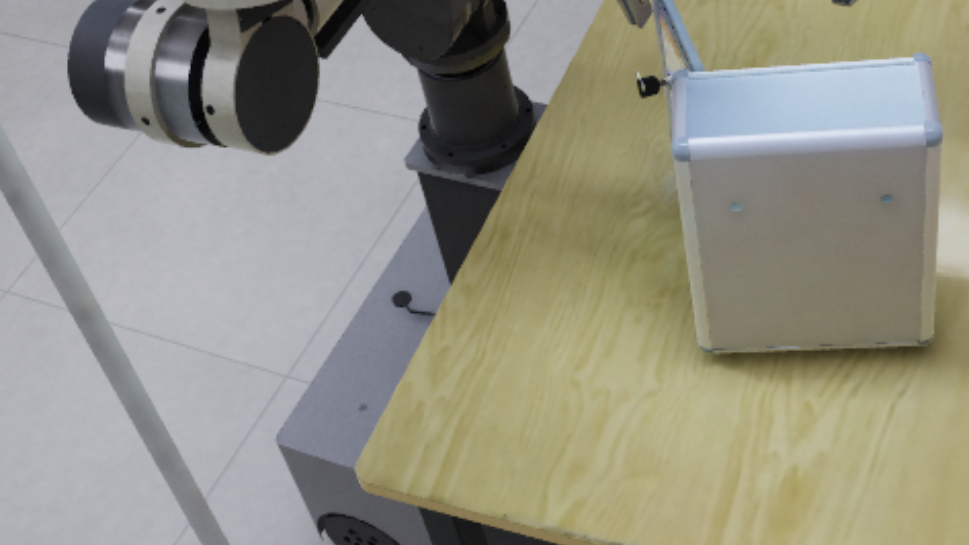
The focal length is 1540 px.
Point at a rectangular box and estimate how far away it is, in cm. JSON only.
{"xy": [838, 173], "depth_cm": 124.2}
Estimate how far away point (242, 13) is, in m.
1.10
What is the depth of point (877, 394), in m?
1.38
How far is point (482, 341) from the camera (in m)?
1.50
